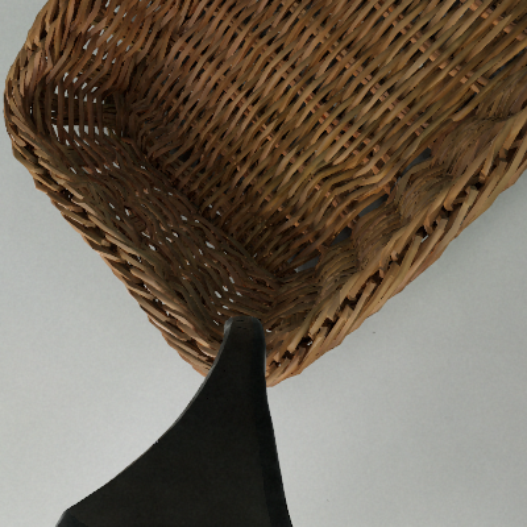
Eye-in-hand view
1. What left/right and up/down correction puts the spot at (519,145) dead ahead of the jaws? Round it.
right by 6 cm, up by 2 cm
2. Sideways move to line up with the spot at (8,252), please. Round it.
left by 18 cm
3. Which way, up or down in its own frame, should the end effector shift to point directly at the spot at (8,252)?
down
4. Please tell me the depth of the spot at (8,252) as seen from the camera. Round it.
40 cm
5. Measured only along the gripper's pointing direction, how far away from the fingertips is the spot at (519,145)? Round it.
10 cm
